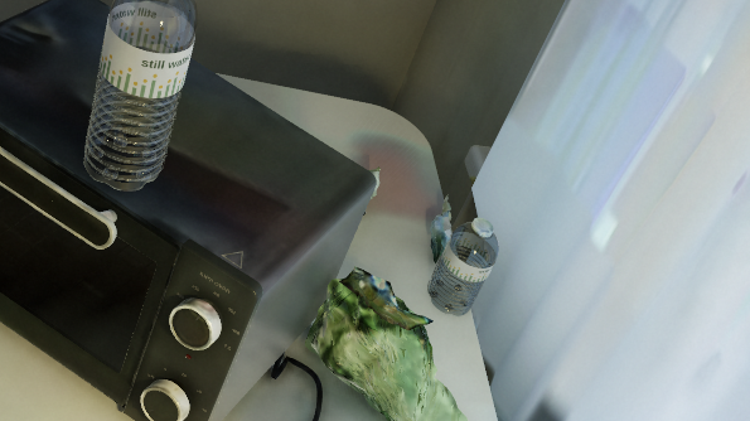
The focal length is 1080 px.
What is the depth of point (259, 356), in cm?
93.9
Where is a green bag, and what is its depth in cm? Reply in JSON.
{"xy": [357, 332], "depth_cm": 99.2}
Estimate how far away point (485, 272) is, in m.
1.140
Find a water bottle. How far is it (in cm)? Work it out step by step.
Position in the image: (163, 32)
Endpoints: (98, 72), (182, 89)
Size in the image = sqrt((182 - 98)**2 + (89 - 72)**2) = 86 px
Real size ~ 6.2 cm
Distance from the camera = focal length * real size / size in the image = 1080 * 6.2 / 86 = 77.9 cm
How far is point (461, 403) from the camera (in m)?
1.085
